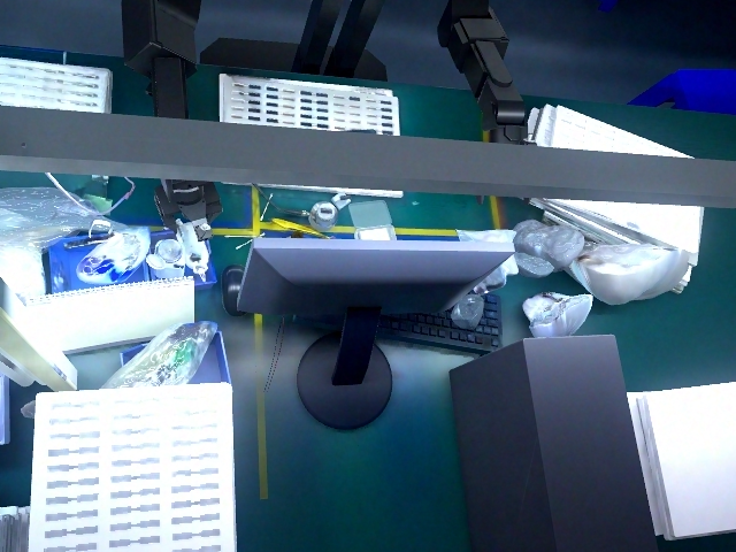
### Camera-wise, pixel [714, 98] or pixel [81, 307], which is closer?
pixel [81, 307]

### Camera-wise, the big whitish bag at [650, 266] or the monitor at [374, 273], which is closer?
the monitor

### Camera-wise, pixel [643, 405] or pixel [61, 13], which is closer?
pixel [643, 405]

